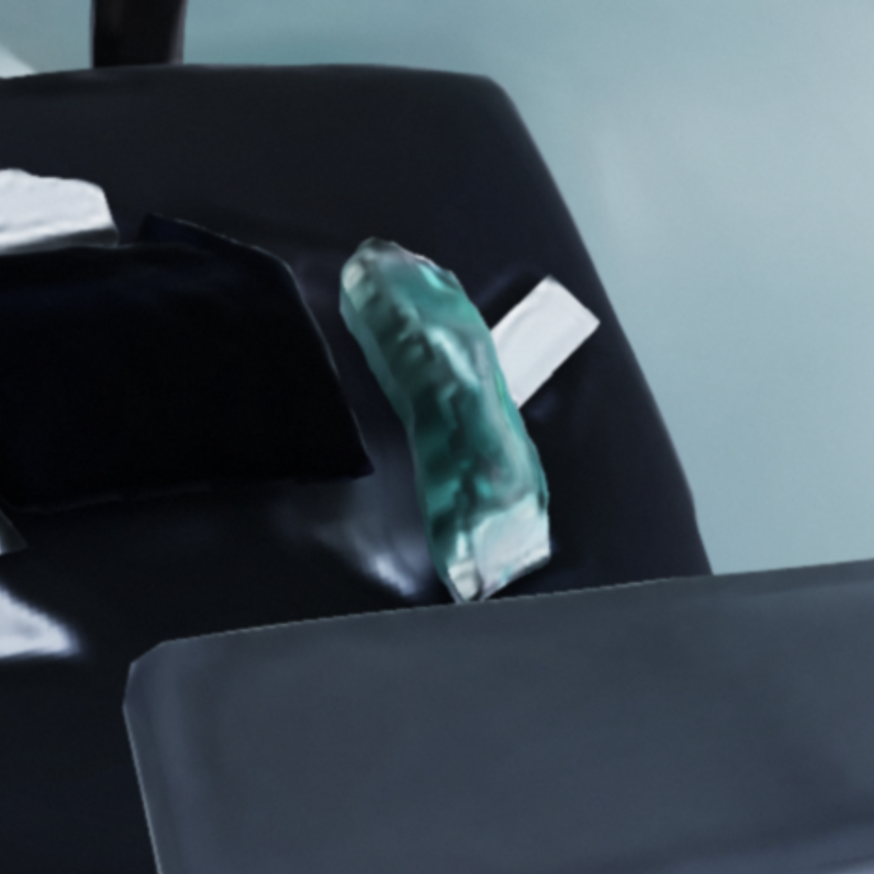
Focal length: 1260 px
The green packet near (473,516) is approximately 5.4cm in width.
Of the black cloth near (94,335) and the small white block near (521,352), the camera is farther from the small white block.
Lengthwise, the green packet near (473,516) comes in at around 18.5cm.
